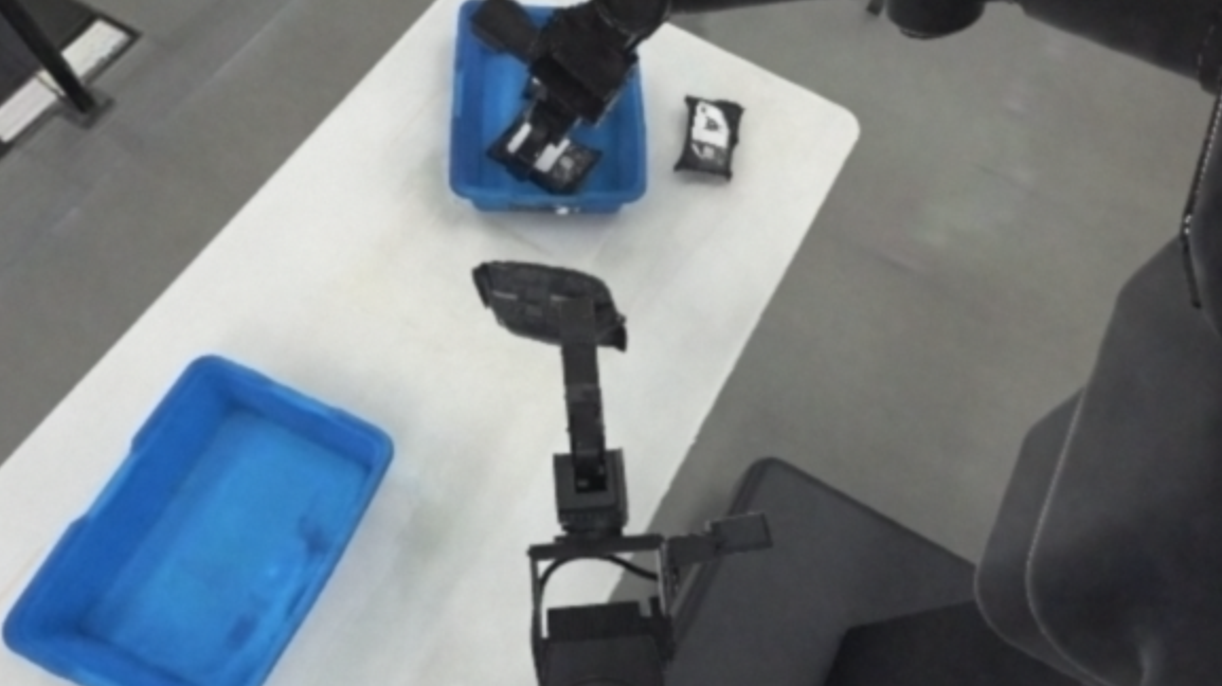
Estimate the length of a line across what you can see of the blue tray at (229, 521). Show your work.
True size ~ 24.3 cm
Edges: (106, 483), (310, 611)
Apparent size = sqrt((310 - 106)**2 + (611 - 483)**2) = 241 px
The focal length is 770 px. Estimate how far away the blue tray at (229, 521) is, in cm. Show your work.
Distance from the camera = focal length * true size / apparent size = 770 * 24.3 / 241 = 77.6 cm
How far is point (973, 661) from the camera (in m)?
0.803
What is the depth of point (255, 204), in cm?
97.4
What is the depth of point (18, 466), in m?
0.825
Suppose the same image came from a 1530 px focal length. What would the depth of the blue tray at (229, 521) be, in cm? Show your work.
Distance from the camera = focal length * true size / apparent size = 1530 * 24.3 / 241 = 154.3 cm
